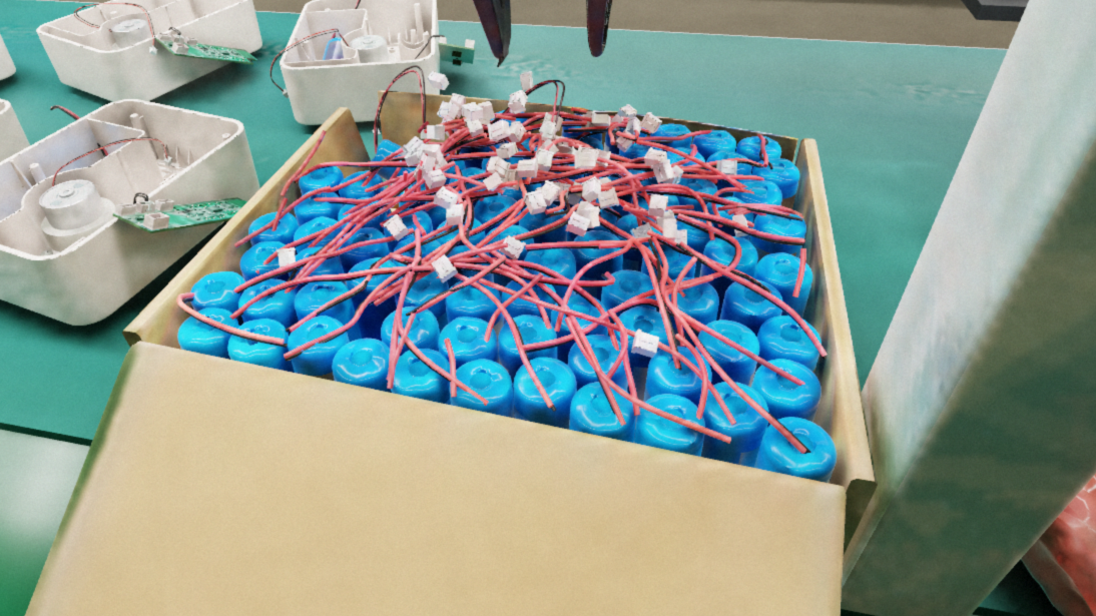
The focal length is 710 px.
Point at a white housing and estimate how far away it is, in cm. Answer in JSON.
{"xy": [155, 22], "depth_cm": 52.6}
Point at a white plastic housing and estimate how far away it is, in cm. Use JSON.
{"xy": [44, 205], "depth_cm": 32.6}
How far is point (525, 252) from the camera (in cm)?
25.1
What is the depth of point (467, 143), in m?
0.29
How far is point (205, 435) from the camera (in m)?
0.20
